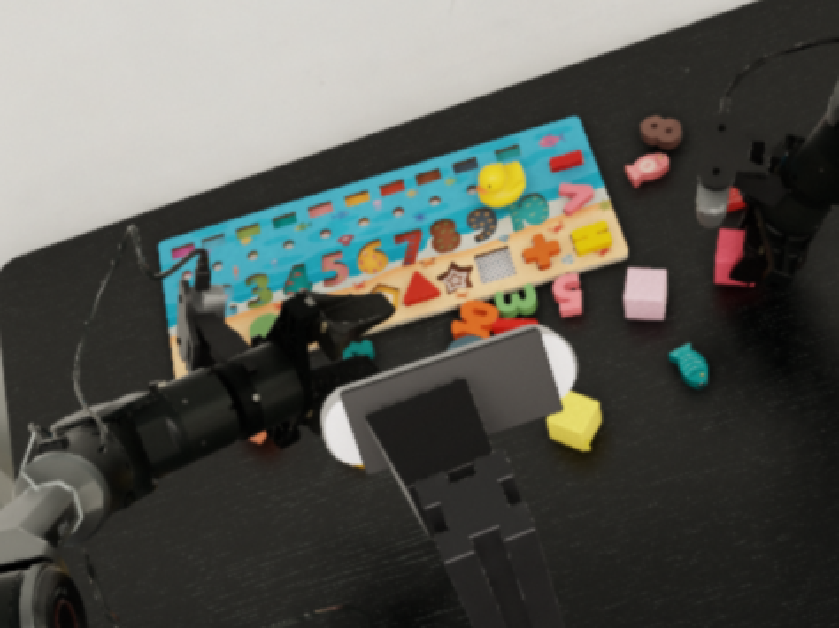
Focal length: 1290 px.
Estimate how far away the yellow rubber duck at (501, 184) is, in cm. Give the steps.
Actual size ≈ 4.8 cm
Opposite edges: (476, 187), (525, 182)
Apparent size = sqrt((525 - 476)^2 + (187 - 182)^2) = 49 px
Distance from the camera = focal length * actual size / apparent size = 1290 * 4.8 / 49 = 126.4 cm
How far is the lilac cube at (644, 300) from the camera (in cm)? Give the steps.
Actual size ≈ 4.6 cm
Opposite edges: (643, 319), (646, 269)
Apparent size = sqrt((646 - 643)^2 + (319 - 269)^2) = 50 px
Distance from the camera = focal length * actual size / apparent size = 1290 * 4.6 / 50 = 118.7 cm
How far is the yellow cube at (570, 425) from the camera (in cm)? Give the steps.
Actual size ≈ 4.6 cm
Opposite edges: (564, 443), (583, 396)
Apparent size = sqrt((583 - 564)^2 + (443 - 396)^2) = 51 px
Distance from the camera = focal length * actual size / apparent size = 1290 * 4.6 / 51 = 116.4 cm
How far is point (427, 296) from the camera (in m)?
1.216
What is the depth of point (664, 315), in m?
1.162
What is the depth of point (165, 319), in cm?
128.9
